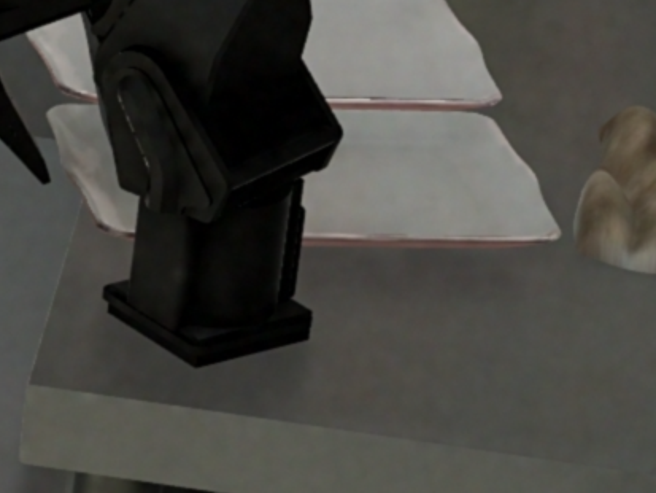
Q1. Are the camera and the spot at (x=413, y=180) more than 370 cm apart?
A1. No

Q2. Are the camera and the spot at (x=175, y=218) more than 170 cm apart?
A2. Yes

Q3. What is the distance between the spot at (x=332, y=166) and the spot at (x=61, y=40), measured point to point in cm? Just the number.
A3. 16

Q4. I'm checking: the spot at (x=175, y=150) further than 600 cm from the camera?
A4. No

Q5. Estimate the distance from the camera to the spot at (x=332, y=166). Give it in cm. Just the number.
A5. 271

